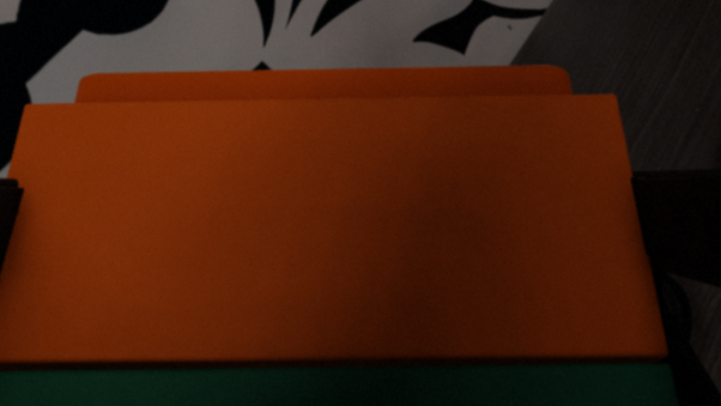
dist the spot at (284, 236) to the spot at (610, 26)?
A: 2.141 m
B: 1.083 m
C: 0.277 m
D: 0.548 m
D
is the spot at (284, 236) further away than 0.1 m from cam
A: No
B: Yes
A
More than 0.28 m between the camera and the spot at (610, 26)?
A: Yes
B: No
A
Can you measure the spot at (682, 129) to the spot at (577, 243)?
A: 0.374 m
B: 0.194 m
A
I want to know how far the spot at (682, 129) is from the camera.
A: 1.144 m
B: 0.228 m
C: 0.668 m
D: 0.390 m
D
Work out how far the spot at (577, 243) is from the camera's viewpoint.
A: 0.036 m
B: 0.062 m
B
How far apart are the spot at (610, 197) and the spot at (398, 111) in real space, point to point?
0.023 m
